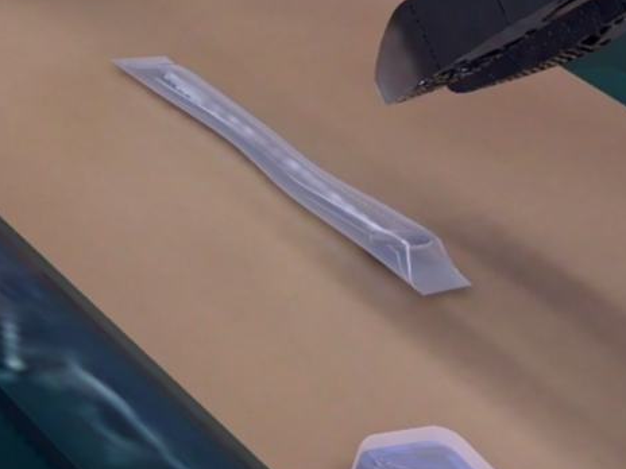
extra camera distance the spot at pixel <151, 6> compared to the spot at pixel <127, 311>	0.24 m
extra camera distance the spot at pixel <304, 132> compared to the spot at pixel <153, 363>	0.19 m
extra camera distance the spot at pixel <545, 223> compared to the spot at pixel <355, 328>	0.12 m
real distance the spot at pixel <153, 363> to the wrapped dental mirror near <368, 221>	0.13 m
